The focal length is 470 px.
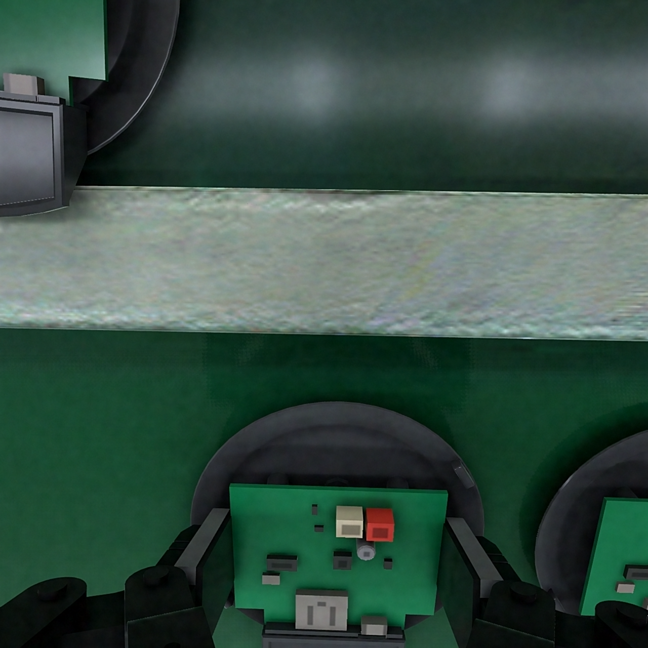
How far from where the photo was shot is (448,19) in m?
0.116

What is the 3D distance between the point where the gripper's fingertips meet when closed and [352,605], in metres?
0.020

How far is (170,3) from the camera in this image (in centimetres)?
11.1

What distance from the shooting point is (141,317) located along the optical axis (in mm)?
135

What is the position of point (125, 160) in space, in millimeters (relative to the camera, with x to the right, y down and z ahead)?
(-54, -44, 128)

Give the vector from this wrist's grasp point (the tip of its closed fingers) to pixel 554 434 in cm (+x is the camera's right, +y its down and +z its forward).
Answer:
(7.0, -3.1, 1.2)

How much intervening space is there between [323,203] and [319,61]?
0.116ft

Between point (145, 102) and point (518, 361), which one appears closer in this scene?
point (145, 102)

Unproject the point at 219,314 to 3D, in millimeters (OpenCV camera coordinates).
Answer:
(-30, -3, 134)

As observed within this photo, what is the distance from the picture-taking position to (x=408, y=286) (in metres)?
0.130

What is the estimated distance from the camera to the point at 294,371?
0.148 metres

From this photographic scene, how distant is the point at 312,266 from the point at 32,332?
0.091 m

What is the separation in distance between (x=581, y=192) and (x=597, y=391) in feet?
0.203

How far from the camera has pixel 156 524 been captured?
16.6 cm

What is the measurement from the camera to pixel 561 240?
124 mm

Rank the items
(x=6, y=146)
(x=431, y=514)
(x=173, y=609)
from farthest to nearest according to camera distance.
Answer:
1. (x=431, y=514)
2. (x=6, y=146)
3. (x=173, y=609)

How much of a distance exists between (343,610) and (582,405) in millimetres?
97

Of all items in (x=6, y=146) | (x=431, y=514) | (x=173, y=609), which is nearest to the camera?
(x=173, y=609)

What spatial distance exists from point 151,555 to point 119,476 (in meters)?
0.033

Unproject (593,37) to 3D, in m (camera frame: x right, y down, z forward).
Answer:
(0.066, -0.071, 0.116)

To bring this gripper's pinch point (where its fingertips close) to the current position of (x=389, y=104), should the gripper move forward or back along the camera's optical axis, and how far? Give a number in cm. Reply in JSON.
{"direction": "back", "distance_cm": 1.8}

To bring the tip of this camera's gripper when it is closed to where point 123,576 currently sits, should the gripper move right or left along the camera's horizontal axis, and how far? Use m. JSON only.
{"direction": "left", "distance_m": 0.077}

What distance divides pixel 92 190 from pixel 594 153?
5.17 inches

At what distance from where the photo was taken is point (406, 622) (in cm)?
15.5

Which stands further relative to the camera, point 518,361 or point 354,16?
point 518,361

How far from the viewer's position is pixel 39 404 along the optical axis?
0.505 ft

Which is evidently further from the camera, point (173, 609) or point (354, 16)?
point (354, 16)
